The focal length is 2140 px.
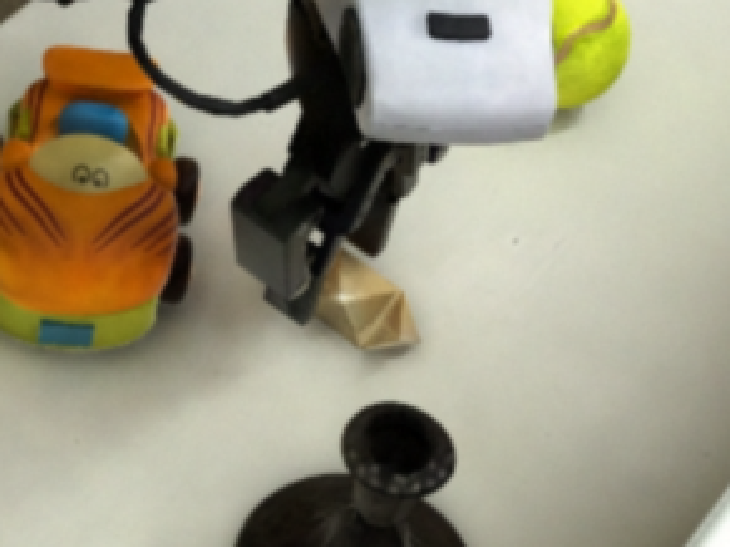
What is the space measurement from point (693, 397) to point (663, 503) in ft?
0.188

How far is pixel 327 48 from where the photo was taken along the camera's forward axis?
2.474 feet

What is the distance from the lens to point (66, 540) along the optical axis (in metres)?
0.824

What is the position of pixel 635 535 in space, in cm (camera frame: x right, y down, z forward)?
(10.8, 10.5, 87.3)

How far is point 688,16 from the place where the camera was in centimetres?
106.8

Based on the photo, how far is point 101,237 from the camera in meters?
0.848

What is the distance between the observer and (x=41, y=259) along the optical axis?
84.4cm

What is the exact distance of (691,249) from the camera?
0.973 metres

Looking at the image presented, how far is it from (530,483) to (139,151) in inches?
8.26

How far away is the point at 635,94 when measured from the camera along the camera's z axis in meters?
1.028

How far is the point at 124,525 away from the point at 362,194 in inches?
6.26

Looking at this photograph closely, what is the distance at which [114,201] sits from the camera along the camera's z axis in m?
0.853

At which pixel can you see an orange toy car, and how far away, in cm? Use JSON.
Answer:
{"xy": [86, 204], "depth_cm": 85.0}

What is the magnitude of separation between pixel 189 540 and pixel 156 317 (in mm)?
107

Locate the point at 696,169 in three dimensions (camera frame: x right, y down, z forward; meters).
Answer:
(0.153, -0.048, 1.004)
